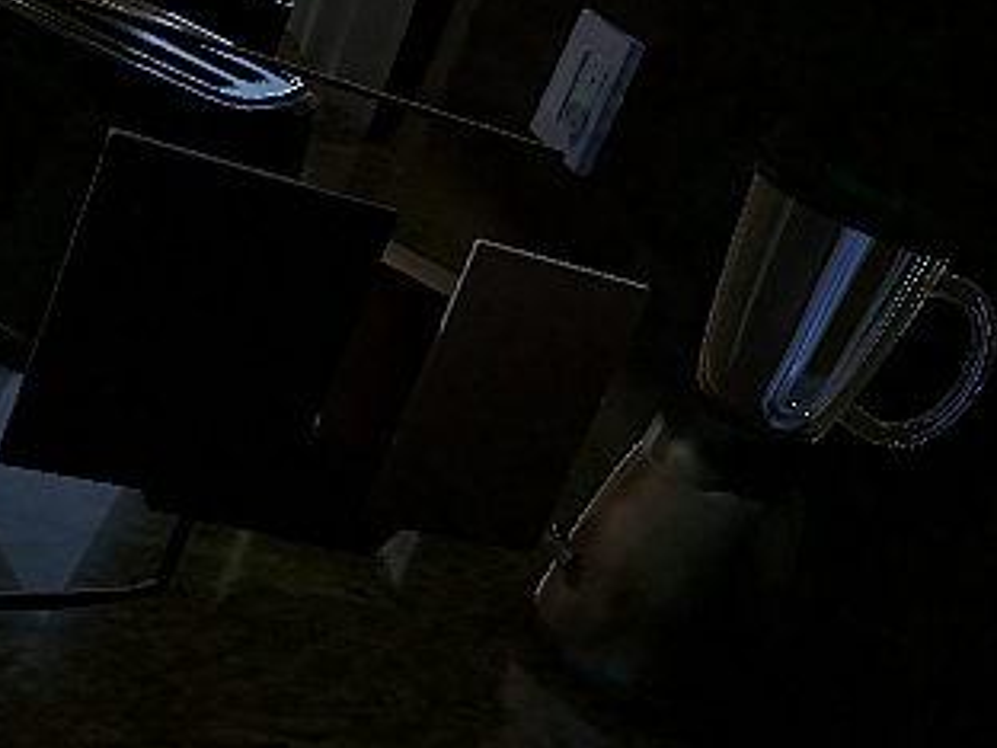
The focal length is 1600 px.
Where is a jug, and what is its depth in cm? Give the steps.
Pixel: (806, 337)
Edges: (722, 273), (993, 357)
Size in pixels = √((993 − 722)² + (357 − 273)²) = 284 px
Physical size ≈ 13.6 cm
Depth = focal length × physical size / size in pixels = 1600 × 13.6 / 284 = 76.6 cm
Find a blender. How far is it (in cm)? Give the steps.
Pixel: (669, 567)
Edges: (557, 517), (785, 591)
Size in pixels = √((785 − 557)² + (591 − 517)²) = 240 px
Physical size ≈ 12.6 cm
Depth = focal length × physical size / size in pixels = 1600 × 12.6 / 240 = 84.0 cm
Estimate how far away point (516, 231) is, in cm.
135.1
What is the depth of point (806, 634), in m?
0.892
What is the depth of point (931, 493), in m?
0.833
